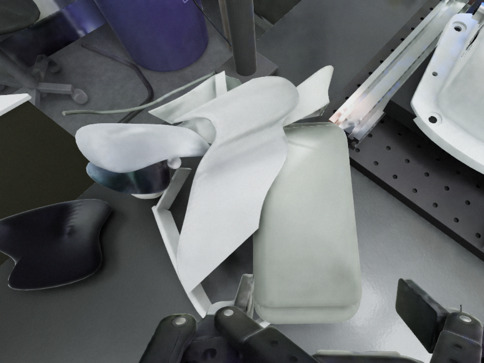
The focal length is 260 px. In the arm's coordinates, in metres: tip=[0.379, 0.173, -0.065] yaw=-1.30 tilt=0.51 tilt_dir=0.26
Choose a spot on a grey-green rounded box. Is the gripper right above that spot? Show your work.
Grey-green rounded box: pixel (301, 190)
Going straight down, the gripper lands at: (316, 281)
Offset right in the image ≈ -0.011 m
Offset up in the image ≈ 0.068 m
Image right, in the arm's axes = (cos(yaw), sin(yaw)) = (cos(-1.30), sin(-1.30)) = (0.267, -0.964)
Image up, in the arm's axes = (-sin(yaw), cos(yaw)) = (0.964, 0.267)
Move = offset right × image right + offset up × image up = -0.011 × (0.267, -0.964) + 0.068 × (0.964, 0.267) = (0.063, 0.029) m
Target = tip + move = (0.379, 0.173) + (0.063, 0.029) = (0.442, 0.202) m
Distance to move = √(0.063² + 0.029²) = 0.069 m
Lined up (within 0.02 m)? 0.069 ≥ 0.02, so no
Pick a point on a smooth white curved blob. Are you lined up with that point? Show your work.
Smooth white curved blob: pixel (116, 158)
Going straight down, the gripper lands at: (316, 281)
Offset right in the image ≈ -0.129 m
Offset up in the image ≈ 0.068 m
Image right, in the arm's axes = (cos(yaw), sin(yaw)) = (cos(-1.30), sin(-1.30)) = (0.267, -0.964)
Image up, in the arm's axes = (-sin(yaw), cos(yaw)) = (0.964, 0.267)
Move = offset right × image right + offset up × image up = -0.129 × (0.267, -0.964) + 0.068 × (0.964, 0.267) = (0.031, 0.143) m
Target = tip + move = (0.379, 0.173) + (0.031, 0.143) = (0.410, 0.316) m
Distance to move = √(0.031² + 0.143²) = 0.146 m
Lined up (within 0.02 m)? 0.146 ≥ 0.02, so no
